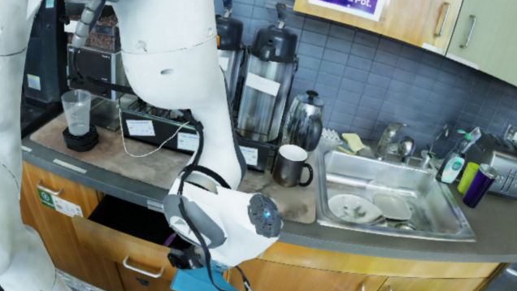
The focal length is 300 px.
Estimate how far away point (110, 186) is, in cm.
67.3
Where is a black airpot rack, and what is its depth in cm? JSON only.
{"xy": [145, 128], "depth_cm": 83.5}
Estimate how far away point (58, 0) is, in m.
0.708
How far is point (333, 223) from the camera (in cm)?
74.8
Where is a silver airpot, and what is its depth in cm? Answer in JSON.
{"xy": [267, 44], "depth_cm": 85.0}
